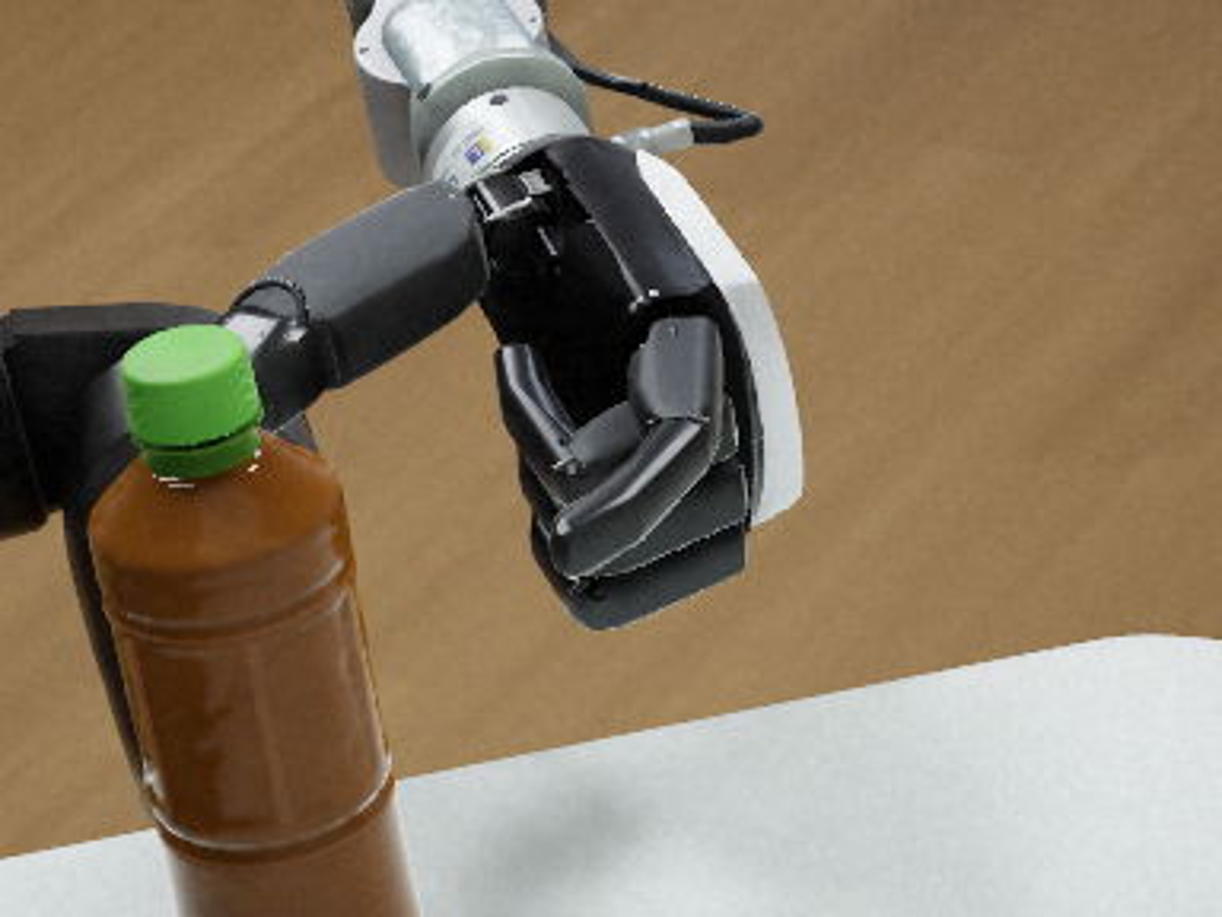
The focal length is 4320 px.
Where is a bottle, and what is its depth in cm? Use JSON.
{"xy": [240, 520], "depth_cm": 100.2}
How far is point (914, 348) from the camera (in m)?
3.007
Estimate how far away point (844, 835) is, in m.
1.167
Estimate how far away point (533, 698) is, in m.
2.679
